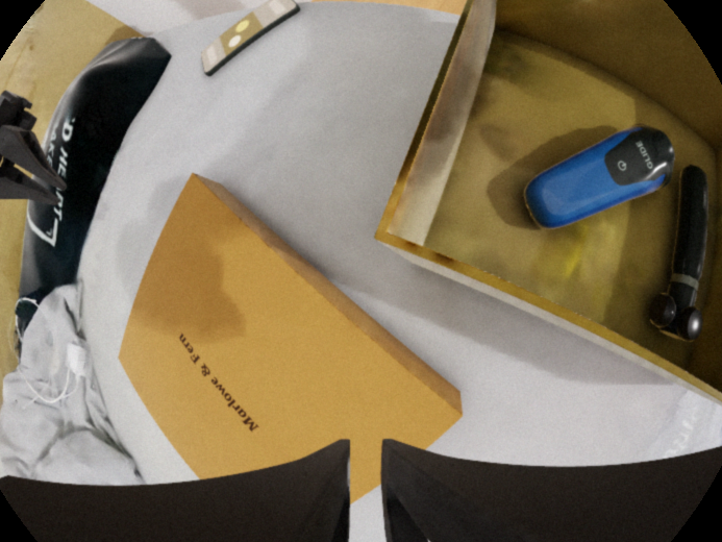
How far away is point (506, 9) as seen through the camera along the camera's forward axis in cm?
15.0

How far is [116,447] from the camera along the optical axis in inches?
12.72

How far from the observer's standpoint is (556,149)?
0.169 m

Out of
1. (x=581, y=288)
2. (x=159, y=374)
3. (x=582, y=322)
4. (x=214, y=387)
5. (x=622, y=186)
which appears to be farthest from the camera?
(x=159, y=374)

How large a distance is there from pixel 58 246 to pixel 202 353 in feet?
1.759

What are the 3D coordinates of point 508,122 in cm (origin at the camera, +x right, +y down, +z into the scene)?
(11.5, -11.5, 18.0)

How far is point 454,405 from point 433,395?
1.6 centimetres

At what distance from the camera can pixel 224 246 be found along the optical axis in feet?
0.657

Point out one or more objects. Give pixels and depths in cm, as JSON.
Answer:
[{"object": "blue electric shaver", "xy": [546, 197], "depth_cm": 14.8}, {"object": "smartphone", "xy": [256, 21], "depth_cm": 25.5}, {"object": "white corded square", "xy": [75, 362], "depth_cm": 32.5}]

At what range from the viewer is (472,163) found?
0.188m

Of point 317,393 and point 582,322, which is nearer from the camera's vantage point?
point 582,322

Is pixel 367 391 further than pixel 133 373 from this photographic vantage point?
No

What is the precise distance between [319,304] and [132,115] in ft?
1.642

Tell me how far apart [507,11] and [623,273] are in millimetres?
237

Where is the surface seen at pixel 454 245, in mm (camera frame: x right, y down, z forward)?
(65, -18, 190)

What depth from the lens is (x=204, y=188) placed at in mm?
211

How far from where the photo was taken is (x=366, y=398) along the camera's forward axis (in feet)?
0.540

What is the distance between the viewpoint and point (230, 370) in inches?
7.69
